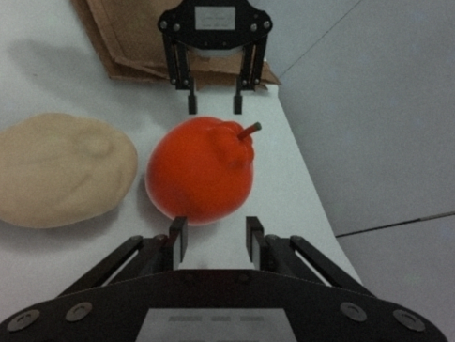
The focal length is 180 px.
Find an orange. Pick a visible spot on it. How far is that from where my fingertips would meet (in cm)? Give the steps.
Where the fingertips would meet: at (216, 232), depth ≈ 10.7 cm
Orange: at (201, 161), depth ≈ 10.5 cm
Forward = object depth − fingertip depth = 10.5 − 10.7 = -0.2 cm
Right of the fingertips ≈ -0.9 cm
Down from the fingertips ≈ -4.1 cm
Straight-line distance = √(forward² + right² + down²) = √((-0.2)² + (-0.9)² + (-4.1)²) = 4.2 cm
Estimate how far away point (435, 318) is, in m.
0.198
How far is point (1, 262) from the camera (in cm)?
8.5
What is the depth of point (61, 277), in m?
0.094
